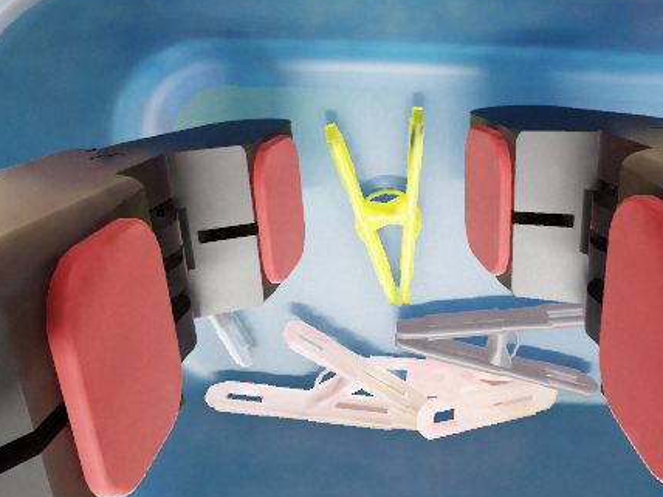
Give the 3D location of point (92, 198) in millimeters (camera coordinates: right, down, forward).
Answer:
(-32, -7, 80)

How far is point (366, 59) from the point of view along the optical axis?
18.3 centimetres

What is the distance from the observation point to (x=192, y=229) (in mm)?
127

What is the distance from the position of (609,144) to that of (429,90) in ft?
0.31

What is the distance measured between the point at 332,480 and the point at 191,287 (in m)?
0.10

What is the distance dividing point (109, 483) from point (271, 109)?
0.14 metres

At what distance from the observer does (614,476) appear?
198 millimetres

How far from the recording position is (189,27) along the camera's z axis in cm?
16.6

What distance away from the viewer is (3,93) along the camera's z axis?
5.68 inches

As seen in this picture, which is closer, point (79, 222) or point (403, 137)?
point (79, 222)

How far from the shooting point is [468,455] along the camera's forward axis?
0.21 meters

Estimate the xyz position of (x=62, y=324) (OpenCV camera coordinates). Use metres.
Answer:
(-0.029, 0.008, 0.065)

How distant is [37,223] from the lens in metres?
0.07

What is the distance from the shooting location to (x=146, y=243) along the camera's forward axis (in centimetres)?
8.5

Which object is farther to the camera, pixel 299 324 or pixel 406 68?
pixel 299 324

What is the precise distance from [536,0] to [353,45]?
6.5 cm

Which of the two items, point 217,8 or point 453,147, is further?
point 453,147
